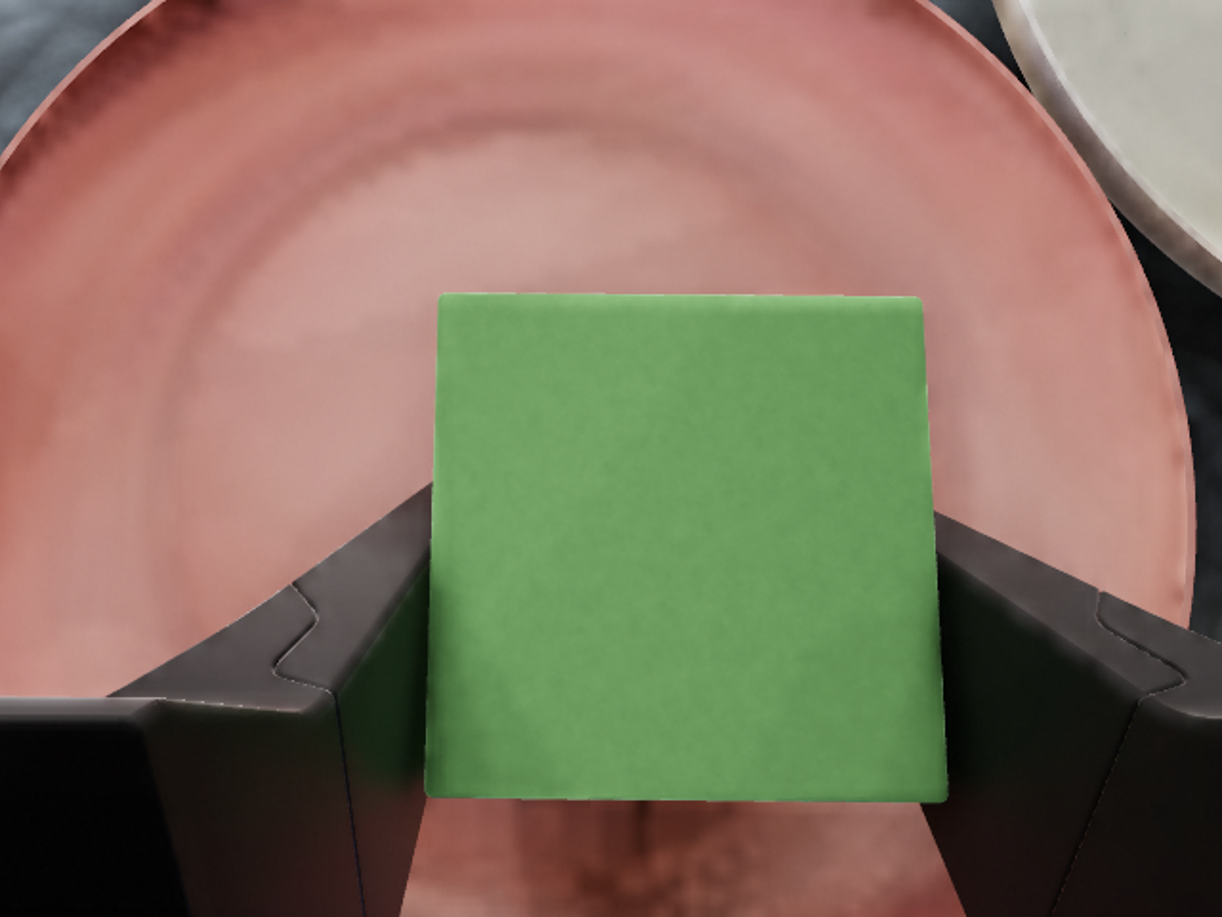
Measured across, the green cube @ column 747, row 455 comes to 4.9 cm.
